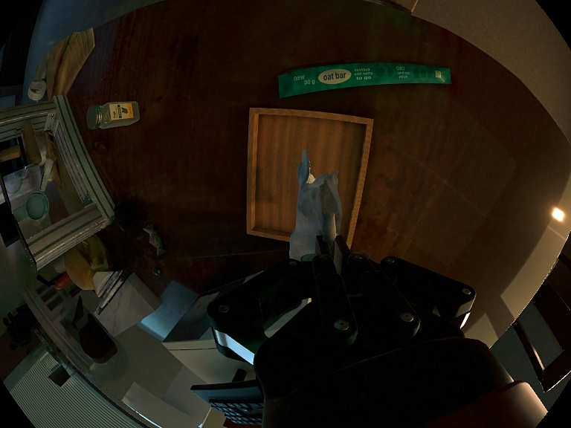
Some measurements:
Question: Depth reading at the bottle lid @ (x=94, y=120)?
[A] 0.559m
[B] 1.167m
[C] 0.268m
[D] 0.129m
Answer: C

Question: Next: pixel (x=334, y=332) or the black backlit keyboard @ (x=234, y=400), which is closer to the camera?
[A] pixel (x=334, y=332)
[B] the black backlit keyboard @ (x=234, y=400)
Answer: A

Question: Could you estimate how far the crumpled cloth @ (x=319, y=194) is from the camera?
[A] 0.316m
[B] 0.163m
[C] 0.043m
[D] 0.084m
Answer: B

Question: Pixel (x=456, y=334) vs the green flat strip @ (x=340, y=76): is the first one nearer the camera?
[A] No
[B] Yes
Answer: B

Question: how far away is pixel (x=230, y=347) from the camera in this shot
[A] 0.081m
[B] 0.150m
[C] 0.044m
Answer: A

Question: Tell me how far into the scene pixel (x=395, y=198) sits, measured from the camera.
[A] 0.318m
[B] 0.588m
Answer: A

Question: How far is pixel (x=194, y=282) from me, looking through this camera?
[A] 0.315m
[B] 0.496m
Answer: B

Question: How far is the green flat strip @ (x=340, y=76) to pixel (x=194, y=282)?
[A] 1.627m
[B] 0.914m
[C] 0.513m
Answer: C

